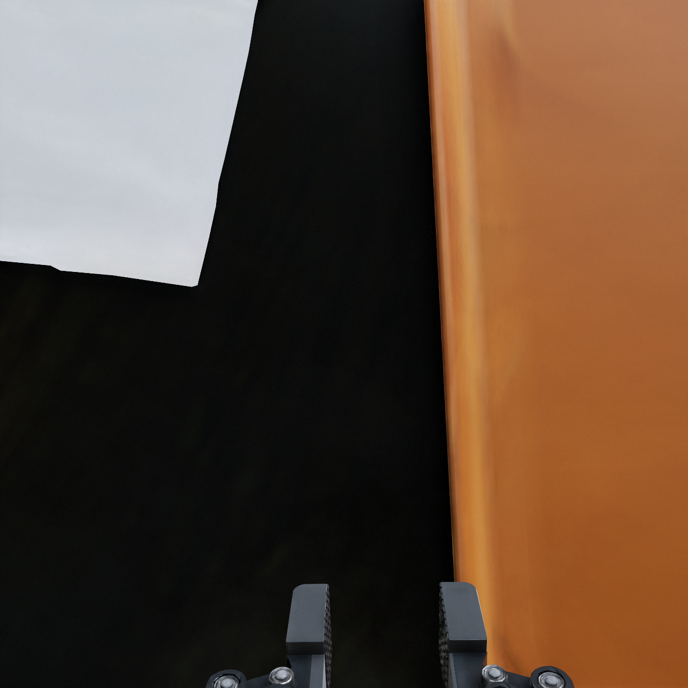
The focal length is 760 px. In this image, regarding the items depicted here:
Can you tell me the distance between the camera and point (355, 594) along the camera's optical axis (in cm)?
24.2

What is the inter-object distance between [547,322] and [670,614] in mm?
97

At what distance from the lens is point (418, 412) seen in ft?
0.809

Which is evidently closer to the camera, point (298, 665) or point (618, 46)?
point (298, 665)

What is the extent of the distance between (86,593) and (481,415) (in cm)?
13.9

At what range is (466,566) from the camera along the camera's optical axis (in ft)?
0.745

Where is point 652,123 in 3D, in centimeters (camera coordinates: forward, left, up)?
(24.8, -10.0, 7.2)

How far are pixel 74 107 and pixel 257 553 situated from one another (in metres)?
0.160

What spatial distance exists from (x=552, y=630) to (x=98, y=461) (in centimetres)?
15.4

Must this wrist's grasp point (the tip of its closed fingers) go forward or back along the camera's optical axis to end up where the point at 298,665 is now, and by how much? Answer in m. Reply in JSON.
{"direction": "back", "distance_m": 0.018}

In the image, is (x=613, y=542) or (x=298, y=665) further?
(x=613, y=542)

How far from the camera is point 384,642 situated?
9.48 inches

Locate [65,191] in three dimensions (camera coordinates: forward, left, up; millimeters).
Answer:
(254, 93, 51)

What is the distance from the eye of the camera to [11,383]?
0.829 feet

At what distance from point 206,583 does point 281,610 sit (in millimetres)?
26

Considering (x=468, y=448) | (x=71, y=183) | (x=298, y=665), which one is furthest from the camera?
(x=71, y=183)

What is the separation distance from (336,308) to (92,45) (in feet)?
0.401

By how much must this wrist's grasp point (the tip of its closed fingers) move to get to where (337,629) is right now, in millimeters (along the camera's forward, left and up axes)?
(73, 11, -28)

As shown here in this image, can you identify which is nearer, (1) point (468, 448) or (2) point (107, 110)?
(1) point (468, 448)

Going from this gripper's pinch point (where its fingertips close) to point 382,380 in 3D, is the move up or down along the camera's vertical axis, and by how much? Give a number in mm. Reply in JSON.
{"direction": "up", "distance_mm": 50}

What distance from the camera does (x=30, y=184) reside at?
255 mm

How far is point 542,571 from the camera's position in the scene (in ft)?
0.779

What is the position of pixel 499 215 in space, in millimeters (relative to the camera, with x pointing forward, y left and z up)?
(248, -51, 42)

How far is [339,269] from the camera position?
0.252 meters

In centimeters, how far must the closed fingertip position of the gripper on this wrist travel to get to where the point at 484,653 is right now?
2.5

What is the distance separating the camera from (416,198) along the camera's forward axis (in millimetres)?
253

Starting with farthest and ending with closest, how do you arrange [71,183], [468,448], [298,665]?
[71,183]
[468,448]
[298,665]
